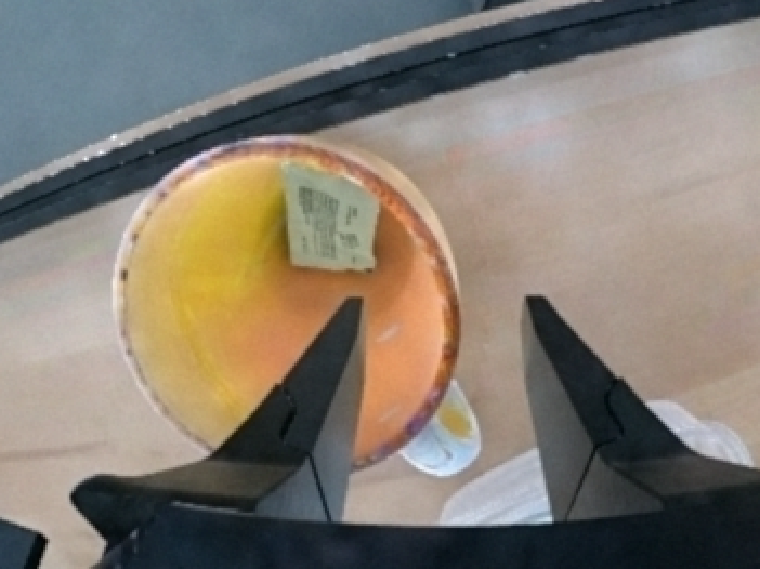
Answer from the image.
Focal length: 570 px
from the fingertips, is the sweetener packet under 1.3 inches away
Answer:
No.
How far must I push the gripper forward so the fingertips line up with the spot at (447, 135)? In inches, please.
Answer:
4.1
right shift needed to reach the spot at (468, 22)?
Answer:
Yes.
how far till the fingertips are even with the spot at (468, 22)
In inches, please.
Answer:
4.9
